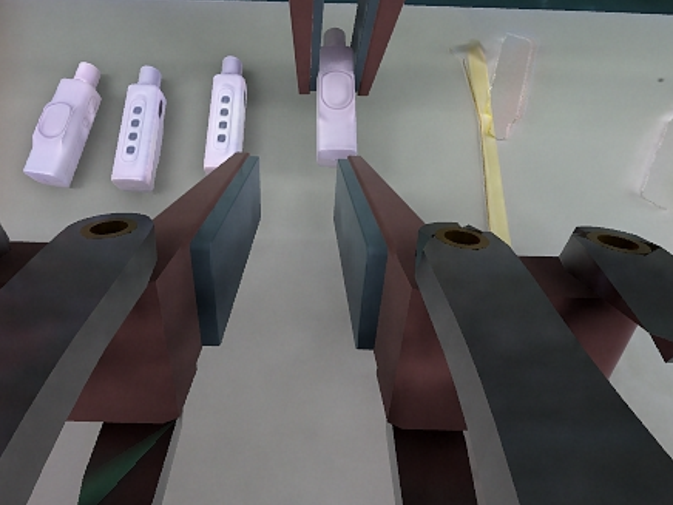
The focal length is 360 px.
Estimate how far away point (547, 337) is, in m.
0.027
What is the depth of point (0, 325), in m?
0.026
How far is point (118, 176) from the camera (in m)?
0.142
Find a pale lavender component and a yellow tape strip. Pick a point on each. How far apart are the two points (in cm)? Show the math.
Pale lavender component: at (54, 149), depth: about 14.5 cm
Yellow tape strip: at (476, 76), depth: about 17.4 cm
Gap in the image plane: about 18.8 cm
Depth gap = 17.4 - 14.5 = 2.9 cm
Straight-line distance = sqrt(gap in the image plane^2 + depth gap^2) = sqrt(18.8^2 + 2.9^2) = 19.0 cm
